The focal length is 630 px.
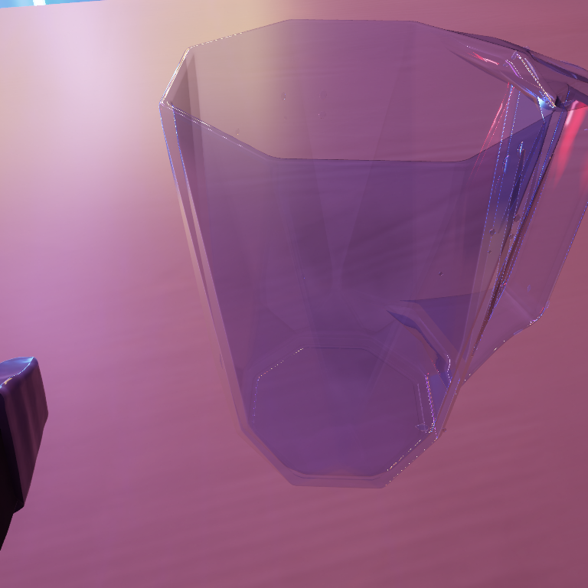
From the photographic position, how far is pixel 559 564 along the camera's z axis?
6.11 inches

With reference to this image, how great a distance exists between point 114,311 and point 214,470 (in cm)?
8.0

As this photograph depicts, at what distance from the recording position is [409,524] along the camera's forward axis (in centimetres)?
16.3

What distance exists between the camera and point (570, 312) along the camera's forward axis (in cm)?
22.8

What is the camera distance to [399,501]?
0.553ft

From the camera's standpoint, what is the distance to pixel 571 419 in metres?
0.190

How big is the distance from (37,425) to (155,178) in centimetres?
23.8

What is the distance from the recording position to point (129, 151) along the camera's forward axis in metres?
0.324

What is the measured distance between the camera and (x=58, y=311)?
0.228 metres

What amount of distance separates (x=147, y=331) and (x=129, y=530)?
0.076m

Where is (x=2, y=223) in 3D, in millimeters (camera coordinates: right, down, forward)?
(-126, -30, 272)

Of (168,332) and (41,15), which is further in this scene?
(41,15)

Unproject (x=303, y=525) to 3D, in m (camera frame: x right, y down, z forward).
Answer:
(0.002, 0.060, 0.163)

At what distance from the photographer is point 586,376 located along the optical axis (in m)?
0.204

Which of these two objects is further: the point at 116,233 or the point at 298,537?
the point at 116,233

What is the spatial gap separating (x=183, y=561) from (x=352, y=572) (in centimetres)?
4.2

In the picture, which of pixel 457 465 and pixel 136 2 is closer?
pixel 457 465
